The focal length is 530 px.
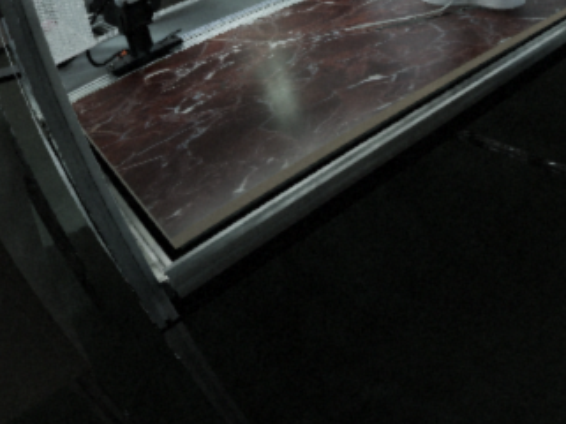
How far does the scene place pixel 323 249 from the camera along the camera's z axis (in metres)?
1.72

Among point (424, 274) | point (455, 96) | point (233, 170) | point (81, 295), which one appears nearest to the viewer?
point (233, 170)

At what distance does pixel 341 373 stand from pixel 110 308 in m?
0.87

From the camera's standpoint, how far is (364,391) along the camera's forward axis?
1.25m

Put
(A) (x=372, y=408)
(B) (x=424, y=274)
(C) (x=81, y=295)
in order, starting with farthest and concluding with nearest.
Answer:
(C) (x=81, y=295), (B) (x=424, y=274), (A) (x=372, y=408)

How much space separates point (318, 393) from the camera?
128.9cm

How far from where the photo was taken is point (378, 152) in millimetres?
713

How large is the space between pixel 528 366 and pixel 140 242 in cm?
94.8

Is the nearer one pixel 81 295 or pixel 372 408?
pixel 372 408

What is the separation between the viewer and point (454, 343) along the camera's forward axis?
4.200ft

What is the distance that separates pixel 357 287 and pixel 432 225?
1.123 ft

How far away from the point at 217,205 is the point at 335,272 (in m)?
1.00

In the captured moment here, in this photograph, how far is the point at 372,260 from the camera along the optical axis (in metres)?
1.61

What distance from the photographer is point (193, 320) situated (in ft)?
5.31

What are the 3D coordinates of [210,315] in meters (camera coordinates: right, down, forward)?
(-0.230, 0.318, 1.617)

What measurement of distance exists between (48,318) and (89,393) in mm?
145

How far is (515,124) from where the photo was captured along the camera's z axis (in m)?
1.99

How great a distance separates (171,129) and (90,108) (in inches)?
12.76

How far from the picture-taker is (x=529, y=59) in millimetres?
866

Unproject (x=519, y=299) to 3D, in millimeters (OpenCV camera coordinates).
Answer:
(629, 251, 1318)

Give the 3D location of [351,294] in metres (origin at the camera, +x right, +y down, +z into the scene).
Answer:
(0.196, 0.241, 1.528)

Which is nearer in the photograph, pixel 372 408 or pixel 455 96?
pixel 455 96
